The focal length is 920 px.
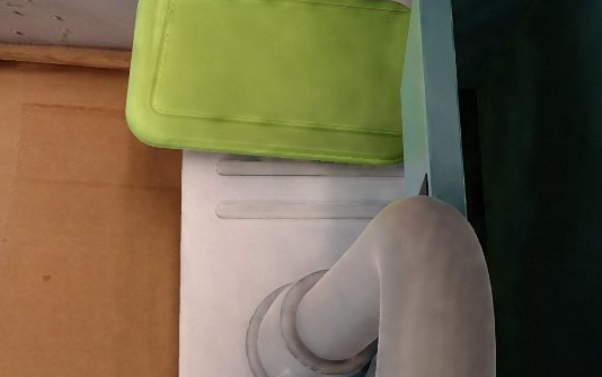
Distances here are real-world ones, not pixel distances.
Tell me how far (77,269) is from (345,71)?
179 millimetres

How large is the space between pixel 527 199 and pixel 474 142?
55 millimetres

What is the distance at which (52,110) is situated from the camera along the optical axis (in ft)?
1.62

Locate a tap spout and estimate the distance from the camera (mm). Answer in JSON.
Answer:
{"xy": [397, 275], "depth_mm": 148}

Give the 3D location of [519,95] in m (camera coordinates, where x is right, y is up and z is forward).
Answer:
(0.071, 0.030, 0.299)

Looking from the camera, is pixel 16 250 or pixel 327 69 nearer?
pixel 327 69

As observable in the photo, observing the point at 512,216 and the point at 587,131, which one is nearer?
the point at 587,131

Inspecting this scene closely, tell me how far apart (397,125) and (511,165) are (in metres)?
0.09

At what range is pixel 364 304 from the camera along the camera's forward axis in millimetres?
205

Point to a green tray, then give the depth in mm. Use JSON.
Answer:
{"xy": [309, 51], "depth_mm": 389}

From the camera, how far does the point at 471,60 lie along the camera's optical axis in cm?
32.5

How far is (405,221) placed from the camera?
0.16 meters

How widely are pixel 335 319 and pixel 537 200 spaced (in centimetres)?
8.4

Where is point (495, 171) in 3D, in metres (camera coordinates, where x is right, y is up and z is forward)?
(0.068, 0.006, 0.324)

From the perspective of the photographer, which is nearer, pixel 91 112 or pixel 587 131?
pixel 587 131

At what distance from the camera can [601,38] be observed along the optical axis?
0.24 meters

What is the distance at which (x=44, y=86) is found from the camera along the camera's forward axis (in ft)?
1.62

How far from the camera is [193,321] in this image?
36.5 centimetres

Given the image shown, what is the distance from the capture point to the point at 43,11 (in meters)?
0.44
